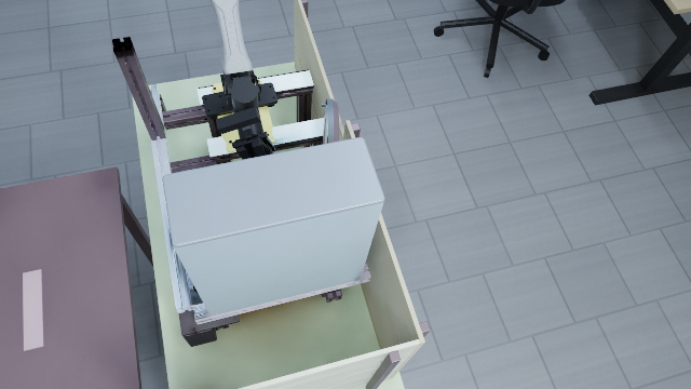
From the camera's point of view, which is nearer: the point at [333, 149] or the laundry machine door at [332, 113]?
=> the point at [333, 149]
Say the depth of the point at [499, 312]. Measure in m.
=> 2.3m
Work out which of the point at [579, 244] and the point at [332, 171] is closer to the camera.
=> the point at [332, 171]
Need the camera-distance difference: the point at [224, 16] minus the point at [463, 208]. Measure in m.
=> -1.3m
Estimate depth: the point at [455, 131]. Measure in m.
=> 2.7m
